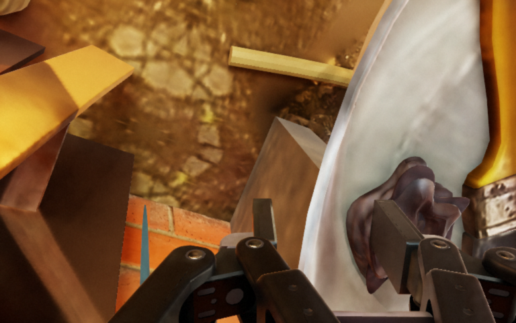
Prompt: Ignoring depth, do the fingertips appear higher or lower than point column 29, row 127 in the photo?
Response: Lower

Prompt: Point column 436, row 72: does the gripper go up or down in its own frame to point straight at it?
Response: Up

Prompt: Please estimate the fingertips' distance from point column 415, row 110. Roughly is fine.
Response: Roughly 4 inches

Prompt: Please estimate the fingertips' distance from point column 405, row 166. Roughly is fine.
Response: Roughly 3 inches

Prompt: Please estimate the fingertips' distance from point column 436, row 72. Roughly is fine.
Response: Roughly 5 inches

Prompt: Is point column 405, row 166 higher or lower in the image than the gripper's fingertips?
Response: Higher

